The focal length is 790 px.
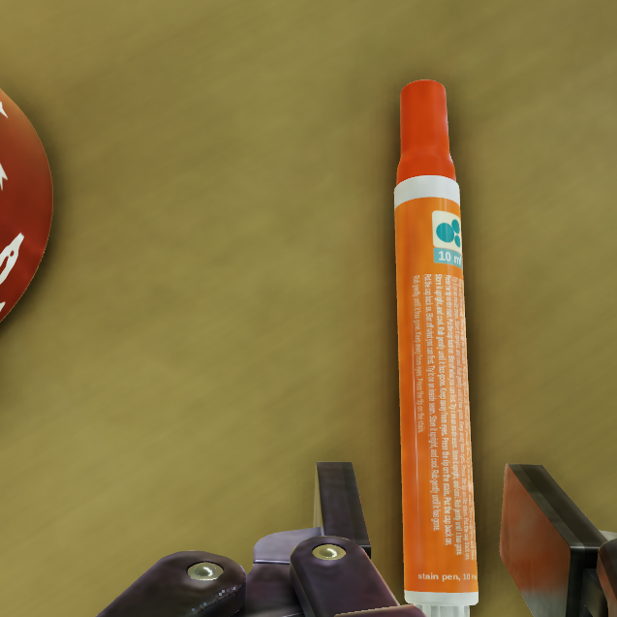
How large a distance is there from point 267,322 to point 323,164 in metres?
0.047

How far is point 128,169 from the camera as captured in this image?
0.212 meters

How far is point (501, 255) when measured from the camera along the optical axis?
208 mm

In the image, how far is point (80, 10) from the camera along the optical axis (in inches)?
8.90

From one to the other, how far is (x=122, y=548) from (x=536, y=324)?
0.381 ft

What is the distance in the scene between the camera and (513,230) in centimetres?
21.0

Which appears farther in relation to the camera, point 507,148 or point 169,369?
point 507,148

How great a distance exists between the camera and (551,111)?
0.725 feet

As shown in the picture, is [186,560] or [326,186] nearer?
[186,560]

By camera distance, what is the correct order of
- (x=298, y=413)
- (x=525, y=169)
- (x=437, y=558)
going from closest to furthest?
(x=437, y=558) < (x=298, y=413) < (x=525, y=169)

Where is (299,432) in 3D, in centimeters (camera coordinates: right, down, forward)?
(-0.2, 3.0, 19.3)

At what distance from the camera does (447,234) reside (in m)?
0.192

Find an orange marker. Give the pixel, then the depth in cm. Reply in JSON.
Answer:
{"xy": [426, 567], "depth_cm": 17.0}

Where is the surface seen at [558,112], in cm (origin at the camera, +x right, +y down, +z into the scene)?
(7.0, -5.4, 22.1)

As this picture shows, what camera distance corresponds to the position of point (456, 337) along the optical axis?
18.5cm

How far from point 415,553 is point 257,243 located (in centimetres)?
8.7

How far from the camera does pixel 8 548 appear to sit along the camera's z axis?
18.3 cm

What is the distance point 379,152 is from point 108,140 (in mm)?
74
